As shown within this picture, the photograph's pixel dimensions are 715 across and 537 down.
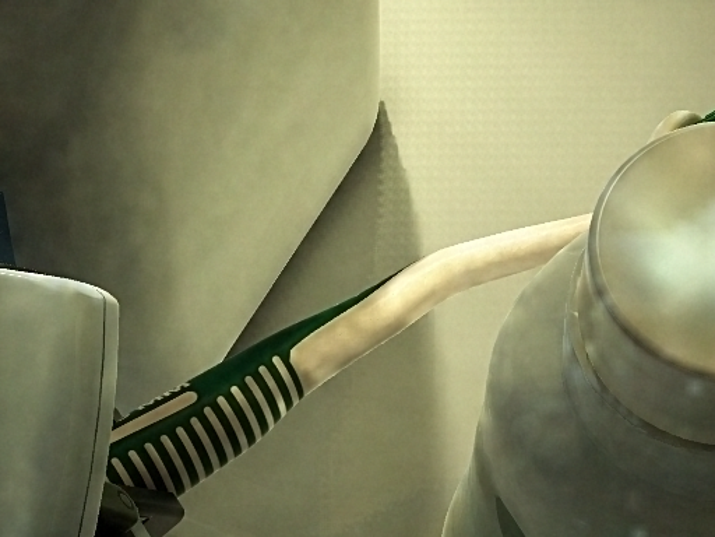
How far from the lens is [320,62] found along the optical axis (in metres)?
0.68

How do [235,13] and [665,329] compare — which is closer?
[665,329]

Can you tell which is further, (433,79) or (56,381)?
(433,79)

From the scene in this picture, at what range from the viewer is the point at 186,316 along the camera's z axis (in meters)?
0.67

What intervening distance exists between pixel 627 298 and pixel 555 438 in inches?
2.24

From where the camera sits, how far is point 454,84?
0.77 meters

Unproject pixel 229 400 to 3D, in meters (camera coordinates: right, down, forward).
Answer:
(-0.032, 0.033, 0.617)

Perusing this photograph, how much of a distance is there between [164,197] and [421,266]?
72 mm

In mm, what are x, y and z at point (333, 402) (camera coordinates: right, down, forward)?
(-7, 39, 711)

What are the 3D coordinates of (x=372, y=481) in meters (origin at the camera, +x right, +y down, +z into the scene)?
(0.004, 0.060, 0.699)

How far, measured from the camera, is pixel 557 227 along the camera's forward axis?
0.64 m

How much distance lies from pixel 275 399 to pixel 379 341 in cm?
3.2

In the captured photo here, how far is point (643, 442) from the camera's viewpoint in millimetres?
488

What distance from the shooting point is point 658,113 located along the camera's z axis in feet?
2.49

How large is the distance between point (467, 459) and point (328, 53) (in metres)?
0.12

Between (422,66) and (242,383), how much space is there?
181 millimetres

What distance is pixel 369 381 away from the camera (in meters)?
0.71

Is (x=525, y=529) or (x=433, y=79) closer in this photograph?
(x=525, y=529)

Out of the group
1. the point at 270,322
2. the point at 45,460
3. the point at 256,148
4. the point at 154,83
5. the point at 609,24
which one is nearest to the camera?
the point at 45,460

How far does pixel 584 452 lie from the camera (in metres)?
0.51

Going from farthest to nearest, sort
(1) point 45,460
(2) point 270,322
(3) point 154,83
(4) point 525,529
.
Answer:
(2) point 270,322
(3) point 154,83
(4) point 525,529
(1) point 45,460

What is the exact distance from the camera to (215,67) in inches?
24.06

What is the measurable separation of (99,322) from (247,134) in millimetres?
241
